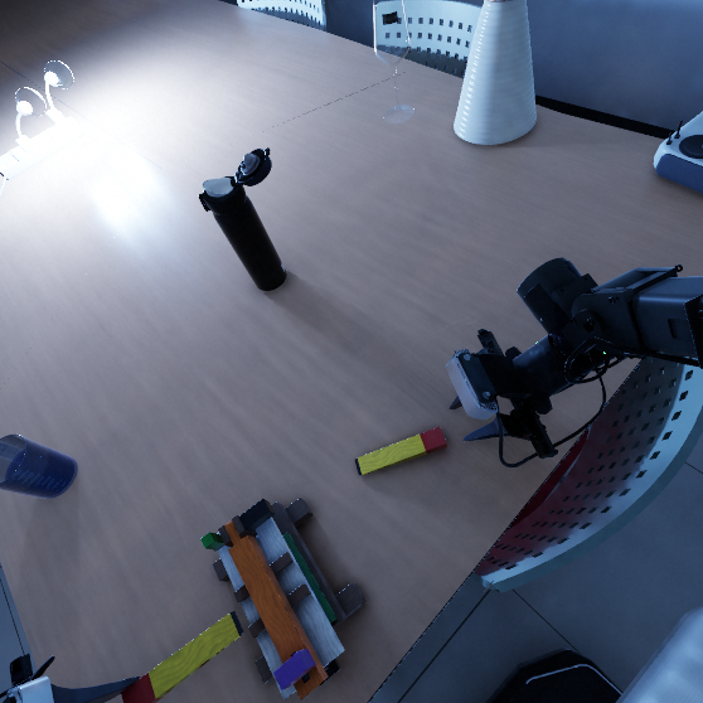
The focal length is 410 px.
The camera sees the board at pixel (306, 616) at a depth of 42.3 cm.
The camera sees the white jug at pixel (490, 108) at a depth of 83.2 cm.
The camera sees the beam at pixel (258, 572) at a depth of 42.8 cm.
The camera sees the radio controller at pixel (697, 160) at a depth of 67.8 cm.
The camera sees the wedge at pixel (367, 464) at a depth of 57.0 cm.
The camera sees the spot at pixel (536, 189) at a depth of 78.6 cm.
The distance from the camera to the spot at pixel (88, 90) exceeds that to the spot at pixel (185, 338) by 73.8 cm.
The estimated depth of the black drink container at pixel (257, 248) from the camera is 71.3 cm.
